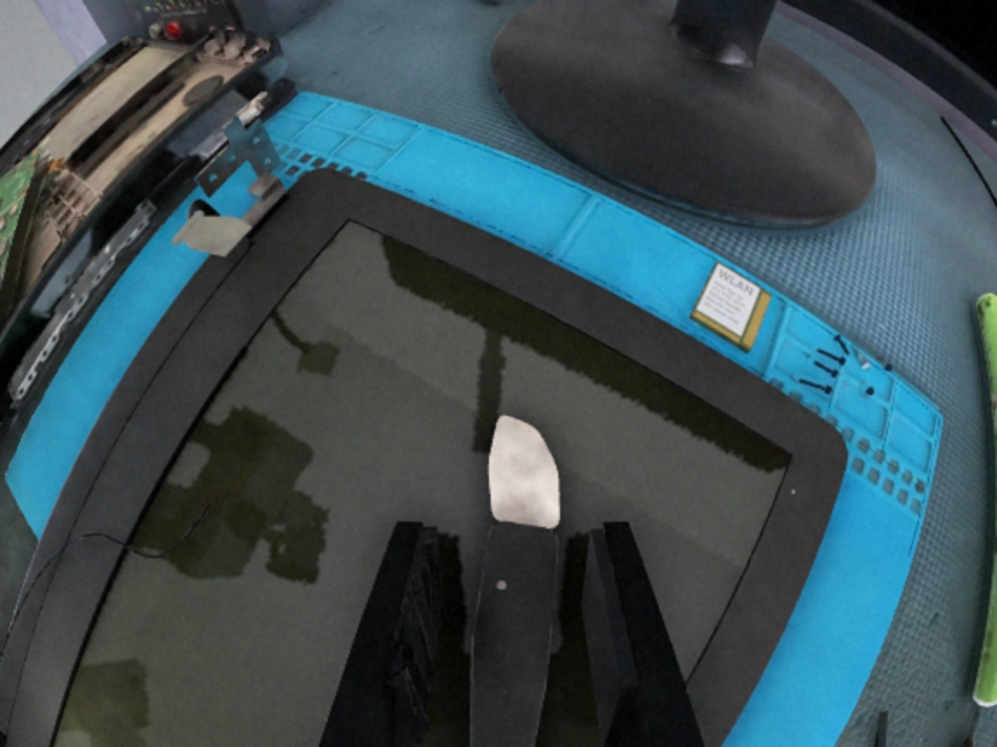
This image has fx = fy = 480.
What's the vertical misalignment between the gripper heading and the black screen panel located at (177, 406), seen in the wrist cam? -> Up 0.027 m.
how much do we translate the arm in the plane perpendicular to the gripper's axis to target the monitor located at (649, 82) -> Right 0.066 m, up 0.152 m.
Guess how far the black screen panel located at (177, 406) is from the lens. -> 0.145 m.
